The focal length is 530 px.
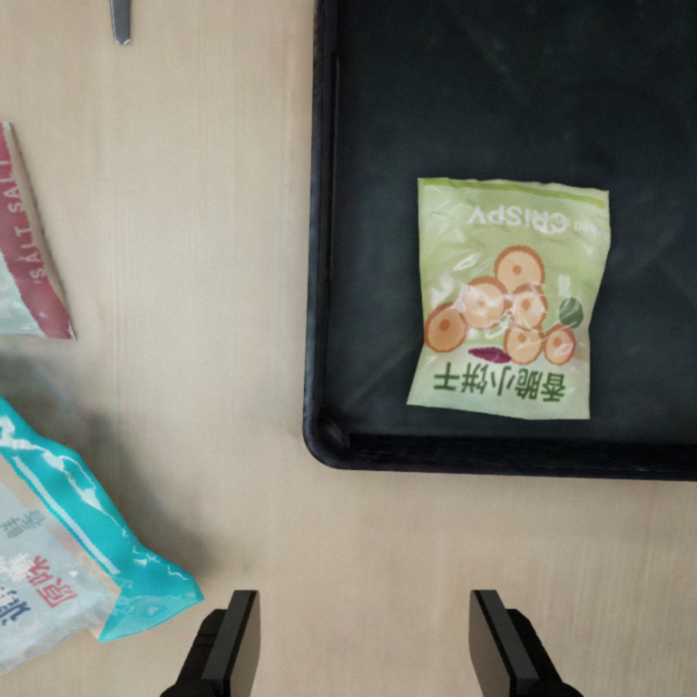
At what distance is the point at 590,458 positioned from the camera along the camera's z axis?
261 millimetres

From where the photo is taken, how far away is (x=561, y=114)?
25.8 centimetres

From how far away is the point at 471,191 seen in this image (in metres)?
0.25

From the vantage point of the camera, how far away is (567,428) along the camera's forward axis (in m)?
0.28

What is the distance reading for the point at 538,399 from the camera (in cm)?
25.8

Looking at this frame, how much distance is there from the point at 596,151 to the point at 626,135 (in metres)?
0.02

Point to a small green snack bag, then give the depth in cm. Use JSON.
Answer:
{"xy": [521, 308], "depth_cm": 24.1}

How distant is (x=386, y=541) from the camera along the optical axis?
0.972ft

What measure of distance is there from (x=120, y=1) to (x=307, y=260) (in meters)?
0.15

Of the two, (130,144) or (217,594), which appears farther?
(217,594)

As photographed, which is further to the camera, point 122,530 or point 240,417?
point 240,417

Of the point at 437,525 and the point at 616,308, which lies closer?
the point at 616,308

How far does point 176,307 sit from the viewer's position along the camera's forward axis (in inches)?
10.89

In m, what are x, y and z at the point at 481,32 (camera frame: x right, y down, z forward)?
(0.063, -0.151, 0.252)

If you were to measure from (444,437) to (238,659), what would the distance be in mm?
174

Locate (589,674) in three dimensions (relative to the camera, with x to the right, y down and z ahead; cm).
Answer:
(14.1, 19.1, 30.9)

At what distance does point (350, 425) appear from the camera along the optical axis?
11.04 inches

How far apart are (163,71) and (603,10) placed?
8.40 inches
